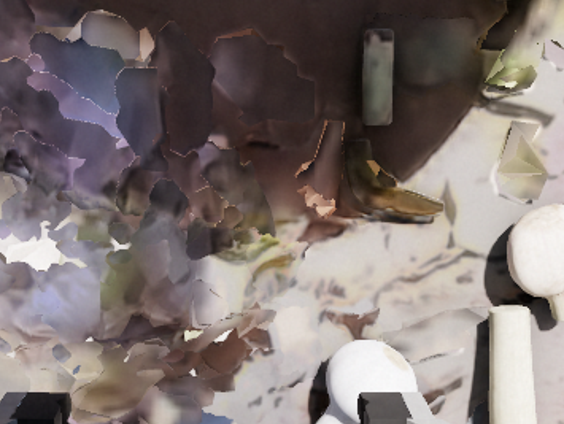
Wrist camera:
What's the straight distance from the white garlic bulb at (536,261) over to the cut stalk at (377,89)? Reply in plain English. The white garlic bulb at (536,261) and the cut stalk at (377,89) are 0.114m apart.
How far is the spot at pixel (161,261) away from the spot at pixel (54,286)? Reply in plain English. The vector from the spot at pixel (161,261) to the spot at pixel (54,286) has a length of 0.051m.
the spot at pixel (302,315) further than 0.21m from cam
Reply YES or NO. YES.
